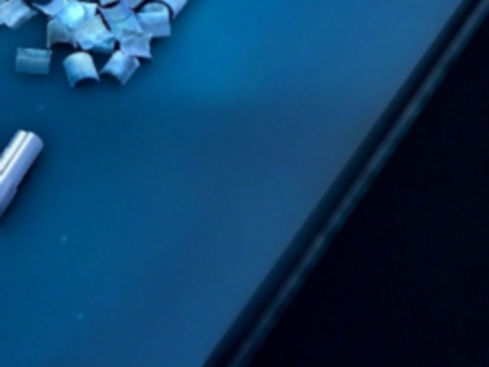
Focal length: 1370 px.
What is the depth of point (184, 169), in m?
0.52
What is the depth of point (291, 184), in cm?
52.1
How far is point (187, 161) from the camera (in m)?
0.52
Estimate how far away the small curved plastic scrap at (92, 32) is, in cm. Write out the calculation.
Real span ~ 1.3 cm
Edge pixels: (76, 40), (105, 26)
Span in pixels = sqrt((105 - 76)**2 + (40 - 26)**2) = 32 px
Depth = focal length * real span / span in pixels = 1370 * 1.3 / 32 = 55.7 cm
